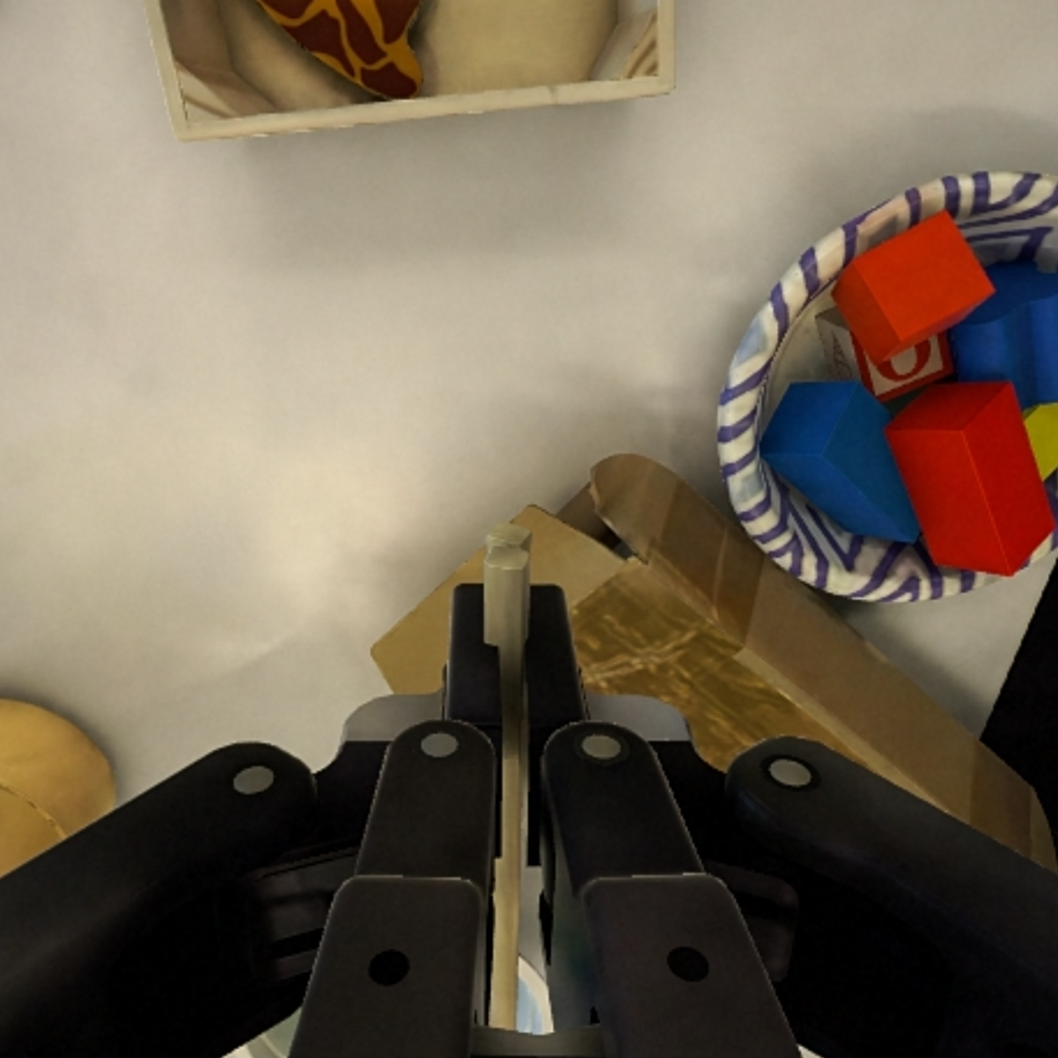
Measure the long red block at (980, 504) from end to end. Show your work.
True size ≈ 6.8 cm
Opposite edges: (940, 384), (1004, 575)
Size in the image = √((1004 - 940)² + (575 - 384)²) = 201 px
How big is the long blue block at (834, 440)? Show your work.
True size ≈ 6.2 cm
Opposite edges: (783, 396), (914, 510)
Size in the image = √((914 - 783)² + (510 - 396)²) = 174 px
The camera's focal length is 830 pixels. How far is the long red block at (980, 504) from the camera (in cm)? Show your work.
Depth = focal length × true size / size in the image = 830 × 6.8 / 201 = 28.1 cm
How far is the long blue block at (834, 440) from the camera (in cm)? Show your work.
Depth = focal length × true size / size in the image = 830 × 6.2 / 174 = 29.6 cm
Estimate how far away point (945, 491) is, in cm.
28.0
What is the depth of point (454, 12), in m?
0.26
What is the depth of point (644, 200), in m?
0.29
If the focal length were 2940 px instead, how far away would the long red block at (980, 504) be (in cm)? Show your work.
Depth = focal length × true size / size in the image = 2940 × 6.8 / 201 = 99.5 cm
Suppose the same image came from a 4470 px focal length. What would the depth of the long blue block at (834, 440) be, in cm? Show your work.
Depth = focal length × true size / size in the image = 4470 × 6.2 / 174 = 159.3 cm
